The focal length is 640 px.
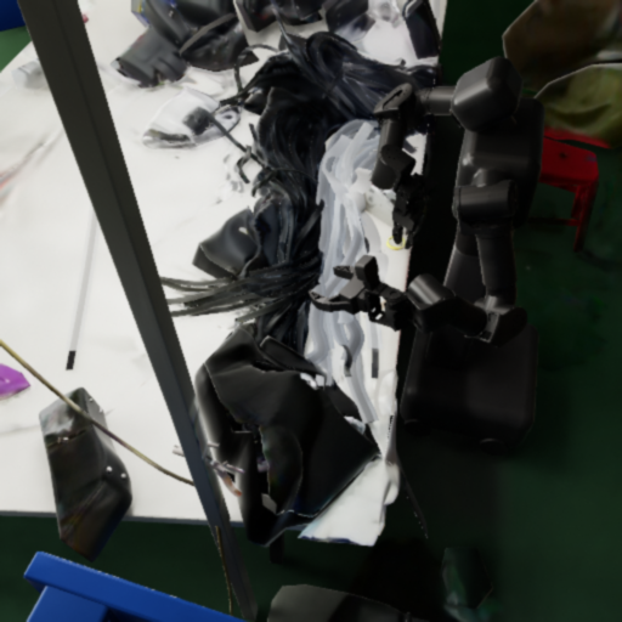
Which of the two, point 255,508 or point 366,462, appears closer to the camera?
point 255,508

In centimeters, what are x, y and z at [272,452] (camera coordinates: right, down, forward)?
(-8.3, 30.6, 137.8)

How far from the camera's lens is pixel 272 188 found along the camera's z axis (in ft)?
7.00

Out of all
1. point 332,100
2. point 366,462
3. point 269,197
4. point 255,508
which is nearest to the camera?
point 255,508

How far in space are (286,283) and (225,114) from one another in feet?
3.16

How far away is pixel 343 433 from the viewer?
1.53 meters

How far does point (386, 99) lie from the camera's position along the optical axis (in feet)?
6.40

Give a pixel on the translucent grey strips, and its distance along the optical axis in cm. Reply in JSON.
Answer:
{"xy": [361, 136], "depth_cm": 235.1}

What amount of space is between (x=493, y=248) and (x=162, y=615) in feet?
3.72

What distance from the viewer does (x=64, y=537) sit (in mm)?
1297

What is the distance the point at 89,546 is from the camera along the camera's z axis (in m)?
1.37

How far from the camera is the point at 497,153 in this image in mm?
1551

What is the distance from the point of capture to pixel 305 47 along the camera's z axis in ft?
8.00

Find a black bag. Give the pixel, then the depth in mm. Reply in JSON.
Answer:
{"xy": [315, 467], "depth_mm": 1486}

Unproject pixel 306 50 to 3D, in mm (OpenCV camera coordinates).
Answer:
(-16, -994, 2430)

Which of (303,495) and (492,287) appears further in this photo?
(492,287)

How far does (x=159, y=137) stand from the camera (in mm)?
2330

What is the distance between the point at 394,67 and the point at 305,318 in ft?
4.42

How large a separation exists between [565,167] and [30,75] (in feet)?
7.54
